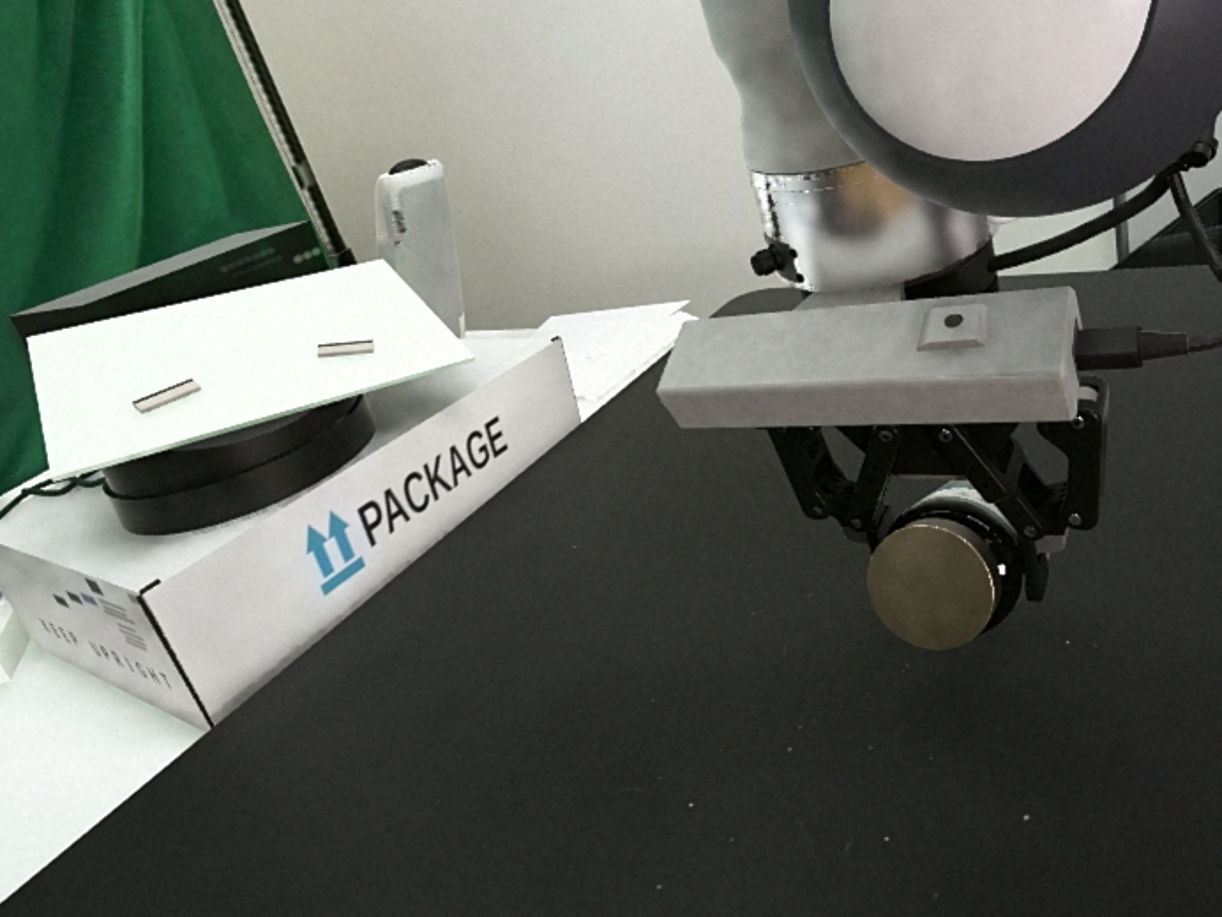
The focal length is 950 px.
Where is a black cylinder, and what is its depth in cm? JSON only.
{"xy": [198, 499], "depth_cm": 66.3}
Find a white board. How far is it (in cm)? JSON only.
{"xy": [265, 338], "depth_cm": 77.5}
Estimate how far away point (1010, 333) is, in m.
0.277
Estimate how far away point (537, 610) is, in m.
0.644
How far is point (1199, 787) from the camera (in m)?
0.397
